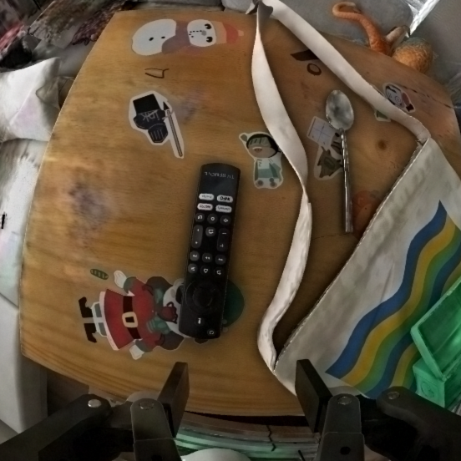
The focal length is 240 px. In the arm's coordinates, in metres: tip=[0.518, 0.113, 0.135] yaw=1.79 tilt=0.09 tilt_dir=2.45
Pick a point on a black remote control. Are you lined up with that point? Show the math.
Black remote control: at (201, 316)
Where the gripper would land: (230, 324)
Gap right in the picture ≈ -0.025 m
Gap up in the picture ≈ 0.013 m
Picture right, in the arm's axes = (cos(yaw), sin(yaw)) = (cos(1.79), sin(1.79)) = (-0.217, 0.976)
Picture up, in the arm's axes = (-sin(yaw), cos(yaw)) = (-0.976, -0.217)
Move = gap right × picture right + gap up × picture up = -0.025 × (-0.217, 0.976) + 0.013 × (-0.976, -0.217) = (-0.007, -0.027) m
Goal = tip + move = (0.518, 0.113) + (-0.007, -0.027) = (0.511, 0.086) m
Length of the move = √((-0.007)² + (-0.027)²) = 0.028 m
Lined up (within 0.02 m)? 0.028 ≥ 0.02, so no
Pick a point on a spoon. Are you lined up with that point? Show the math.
Spoon: at (335, 108)
Where the gripper would land: (230, 324)
Gap right in the picture ≈ 0.121 m
Gap up in the picture ≈ 0.227 m
Picture right, in the arm's axes = (cos(yaw), sin(yaw)) = (cos(1.79), sin(1.79)) = (-0.217, 0.976)
Picture up, in the arm's axes = (-sin(yaw), cos(yaw)) = (-0.976, -0.217)
Move = gap right × picture right + gap up × picture up = 0.121 × (-0.217, 0.976) + 0.227 × (-0.976, -0.217) = (-0.248, 0.069) m
Goal = tip + move = (0.518, 0.113) + (-0.248, 0.069) = (0.270, 0.182) m
Length of the move = √((-0.248)² + 0.069²) = 0.257 m
Lined up (within 0.02 m)? 0.257 ≥ 0.02, so no
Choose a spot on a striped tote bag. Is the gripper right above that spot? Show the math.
Striped tote bag: at (404, 272)
Where the gripper would land: (230, 324)
Gap right in the picture ≈ 0.194 m
Gap up in the picture ≈ 0.036 m
Picture right, in the arm's axes = (cos(yaw), sin(yaw)) = (cos(1.79), sin(1.79)) = (-0.217, 0.976)
Picture up, in the arm's axes = (-sin(yaw), cos(yaw)) = (-0.976, -0.217)
Move = gap right × picture right + gap up × picture up = 0.194 × (-0.217, 0.976) + 0.036 × (-0.976, -0.217) = (-0.077, 0.182) m
Goal = tip + move = (0.518, 0.113) + (-0.077, 0.182) = (0.441, 0.295) m
Length of the move = √((-0.077)² + 0.182²) = 0.198 m
Lined up (within 0.02 m)? 0.198 ≥ 0.02, so no
